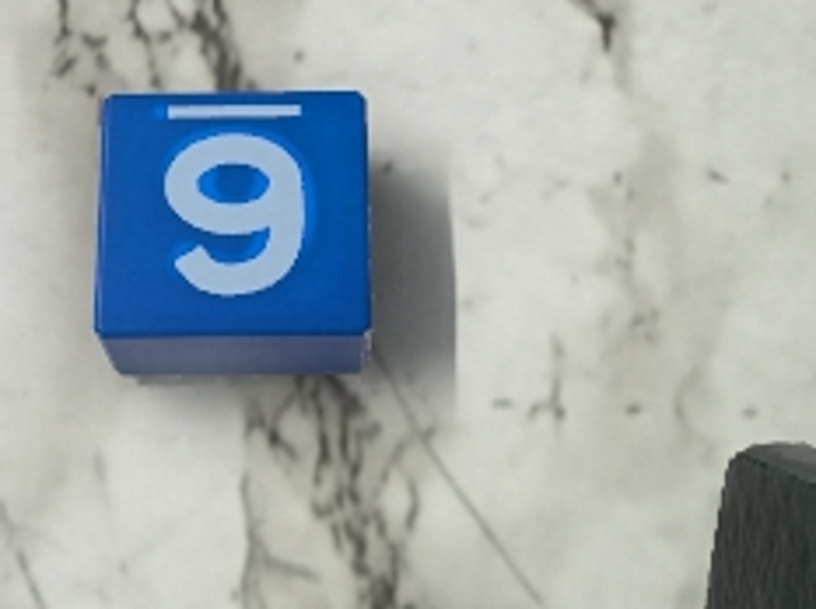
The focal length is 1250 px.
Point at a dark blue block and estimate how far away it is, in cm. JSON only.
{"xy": [187, 281], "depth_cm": 13.5}
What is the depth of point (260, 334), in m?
0.13
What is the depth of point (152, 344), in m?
0.14
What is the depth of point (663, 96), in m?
0.16
